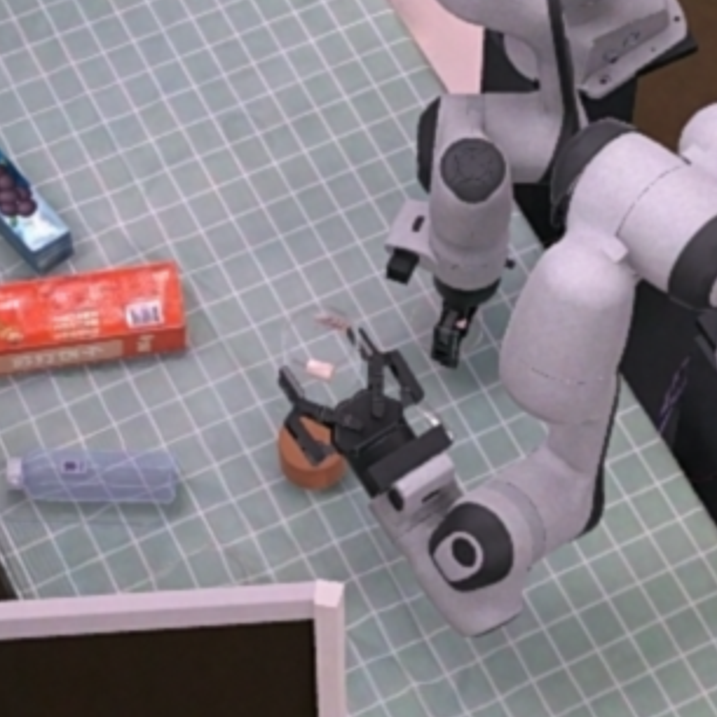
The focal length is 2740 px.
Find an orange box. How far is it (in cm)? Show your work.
Pixel: (108, 310)
Edge pixels: (76, 274), (89, 362)
Apparent size = √((89 − 76)² + (362 − 274)²) = 89 px
True size ≈ 10.0 cm
Depth = focal length × true size / apparent size = 2740 × 10.0 / 89 = 307.9 cm
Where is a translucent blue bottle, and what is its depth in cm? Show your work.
Pixel: (57, 483)
Edge pixels: (21, 473), (175, 477)
Apparent size = √((175 − 21)² + (477 − 473)²) = 154 px
True size ≈ 16.4 cm
Depth = focal length × true size / apparent size = 2740 × 16.4 / 154 = 291.8 cm
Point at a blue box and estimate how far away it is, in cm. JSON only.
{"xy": [10, 195], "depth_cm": 312.3}
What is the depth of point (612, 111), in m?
3.391
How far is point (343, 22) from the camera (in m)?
3.340
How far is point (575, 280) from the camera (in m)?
2.497
